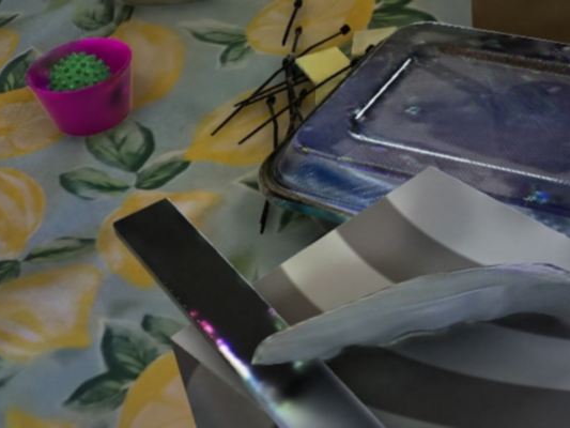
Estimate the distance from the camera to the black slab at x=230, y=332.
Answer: 17.4 inches.
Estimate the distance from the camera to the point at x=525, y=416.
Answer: 15.7 inches.
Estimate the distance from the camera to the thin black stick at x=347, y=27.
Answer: 32.3 inches.
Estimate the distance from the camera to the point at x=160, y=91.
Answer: 32.1 inches.
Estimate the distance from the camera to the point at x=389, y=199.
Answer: 19.2 inches.
